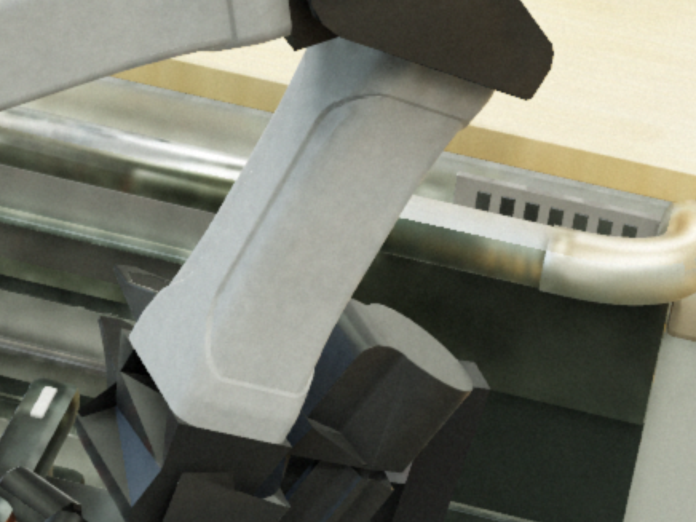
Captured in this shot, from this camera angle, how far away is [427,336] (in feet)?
3.69

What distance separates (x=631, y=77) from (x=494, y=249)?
15.1 cm

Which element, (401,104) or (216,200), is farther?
(216,200)

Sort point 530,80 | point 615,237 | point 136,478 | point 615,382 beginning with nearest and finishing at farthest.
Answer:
point 530,80
point 136,478
point 615,237
point 615,382

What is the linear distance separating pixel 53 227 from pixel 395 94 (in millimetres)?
361

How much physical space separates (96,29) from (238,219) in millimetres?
135

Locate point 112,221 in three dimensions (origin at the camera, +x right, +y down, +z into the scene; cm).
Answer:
(-11.8, -2.0, 129.2)

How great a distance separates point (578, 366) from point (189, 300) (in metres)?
0.30

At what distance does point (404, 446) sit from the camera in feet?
3.58

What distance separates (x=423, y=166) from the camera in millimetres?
1012

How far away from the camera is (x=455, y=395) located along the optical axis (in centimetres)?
108.8

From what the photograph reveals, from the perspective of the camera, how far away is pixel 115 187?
1.22 meters

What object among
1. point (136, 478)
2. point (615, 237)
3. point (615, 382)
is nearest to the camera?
point (136, 478)

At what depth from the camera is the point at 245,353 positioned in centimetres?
102.6

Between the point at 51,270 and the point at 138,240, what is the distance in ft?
0.19

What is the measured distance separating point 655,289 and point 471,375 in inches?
3.66

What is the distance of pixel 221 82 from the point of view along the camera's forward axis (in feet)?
4.10

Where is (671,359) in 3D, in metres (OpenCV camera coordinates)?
(0.160, 0.049, 1.276)

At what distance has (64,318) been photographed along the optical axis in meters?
1.35

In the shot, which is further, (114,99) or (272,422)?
(114,99)

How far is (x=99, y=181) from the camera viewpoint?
121.7 cm

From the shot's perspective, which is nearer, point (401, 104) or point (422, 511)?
point (401, 104)

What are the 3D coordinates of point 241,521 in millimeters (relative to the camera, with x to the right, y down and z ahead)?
(-43, 107, 1060)
